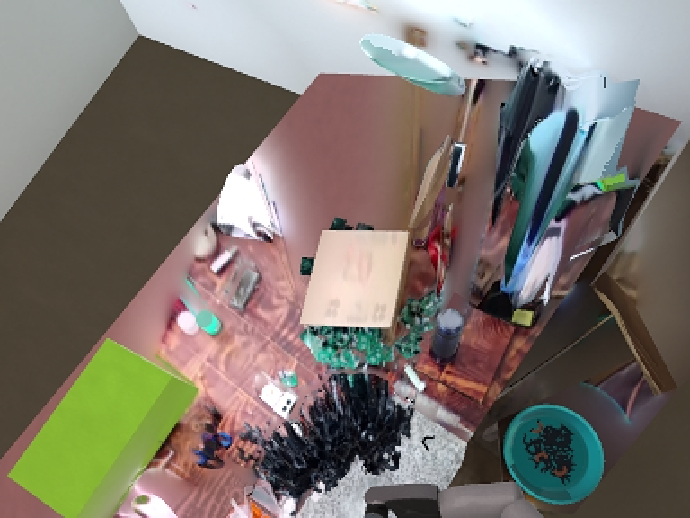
- How far into the scene is the wooden board at x=471, y=382, counting from the camera?
A) 10.09 metres B) 1.82 metres C) 5.70 metres D) 3.22 metres
- B) 1.82 metres
- Can you tell me which is farther away, the spot at pixel x=268, y=225 or the speckled slab at x=441, y=457?
A) the speckled slab at x=441, y=457 B) the spot at pixel x=268, y=225
- B) the spot at pixel x=268, y=225
- What distance is the spot at pixel x=633, y=414 from the camera at?
A) 2.02 metres B) 2.91 metres
- A) 2.02 metres
